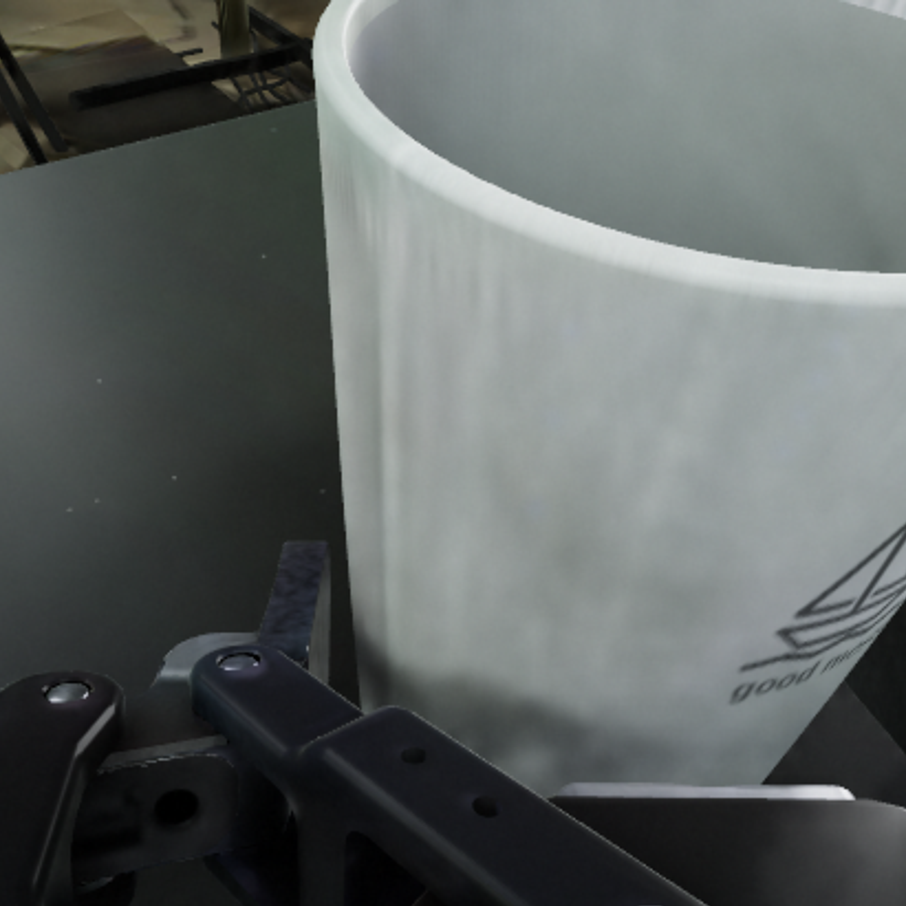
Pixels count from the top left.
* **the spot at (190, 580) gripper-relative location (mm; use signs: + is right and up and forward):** [-75, -16, +32]
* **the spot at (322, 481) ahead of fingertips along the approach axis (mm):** 60
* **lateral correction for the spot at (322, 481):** left
